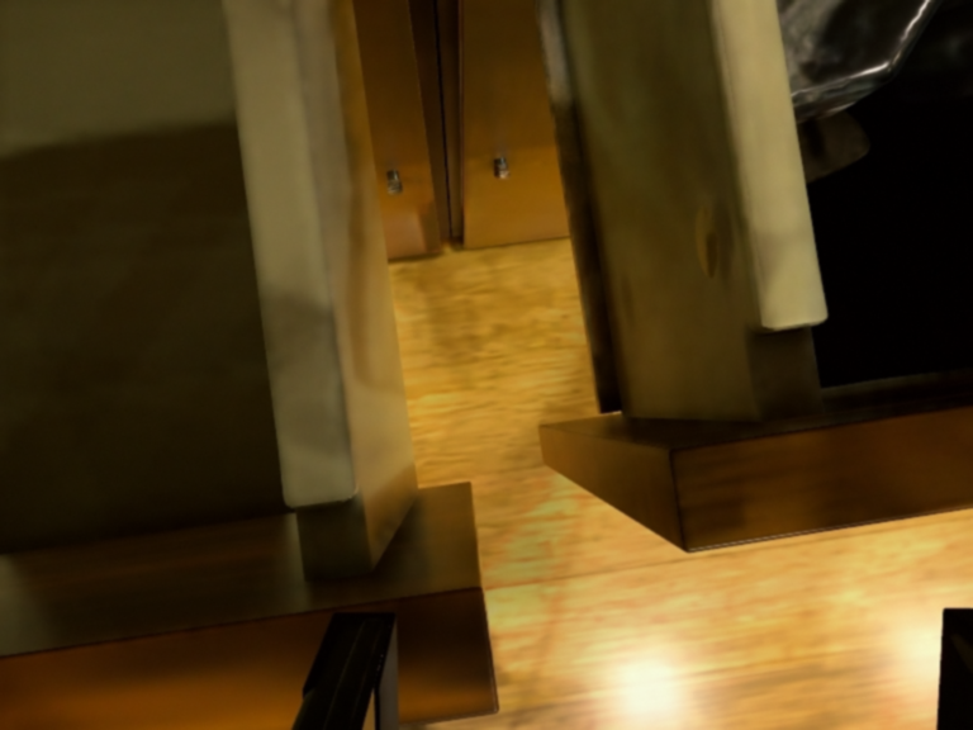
[INFO] point 860,491 lateral offset from jaws: right: 4cm
[INFO] point 350,302 left-right relation to gripper: left
[INFO] point 350,302 vertical alignment error from the gripper axis, hand camera: up: 4cm
[INFO] end effector tip to point 212,136 distance: 29cm
[INFO] point 860,491 depth along approach from fingertips: 4cm
[INFO] fingertip approach offset of point 350,302: 9cm
